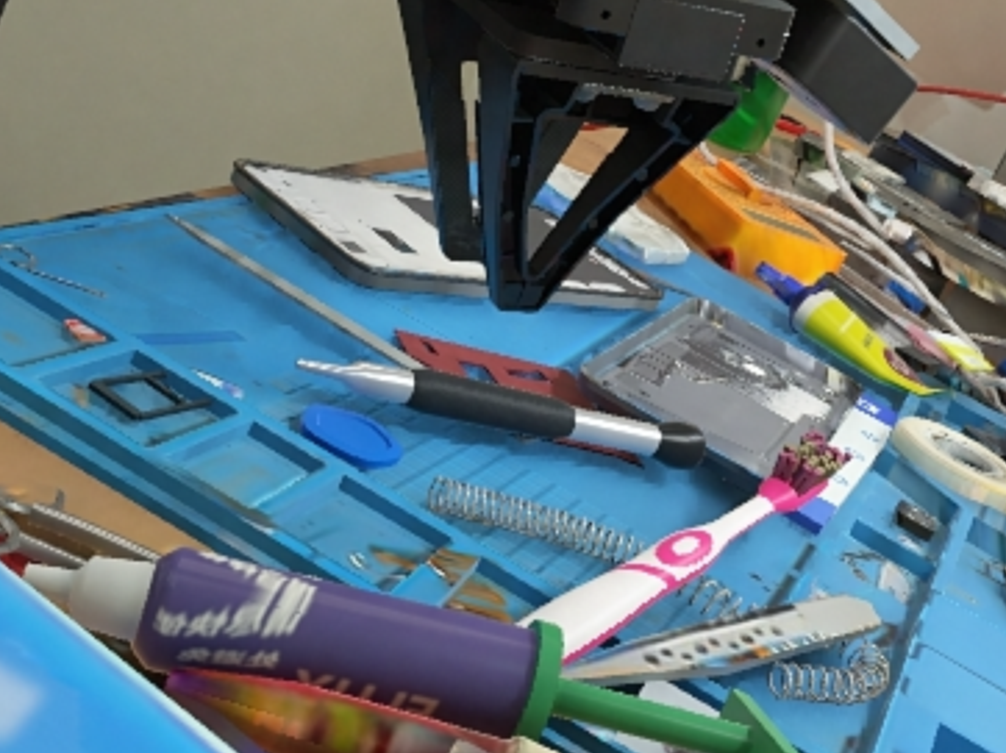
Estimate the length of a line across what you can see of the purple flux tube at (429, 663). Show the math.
Actual span ≈ 14.2 cm
Endpoints: (25, 572), (791, 746)
Span in pixels = √((791 − 25)² + (746 − 572)²) = 786 px
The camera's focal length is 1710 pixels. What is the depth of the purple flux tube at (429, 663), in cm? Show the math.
Distance = focal length × actual span / span in pixels = 1710 × 14.2 / 786 = 30.9 cm
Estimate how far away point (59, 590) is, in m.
0.294
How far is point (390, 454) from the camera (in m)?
0.420
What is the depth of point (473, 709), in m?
0.311
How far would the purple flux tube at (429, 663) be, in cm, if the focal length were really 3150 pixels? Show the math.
Distance = focal length × actual span / span in pixels = 3150 × 14.2 / 786 = 56.9 cm
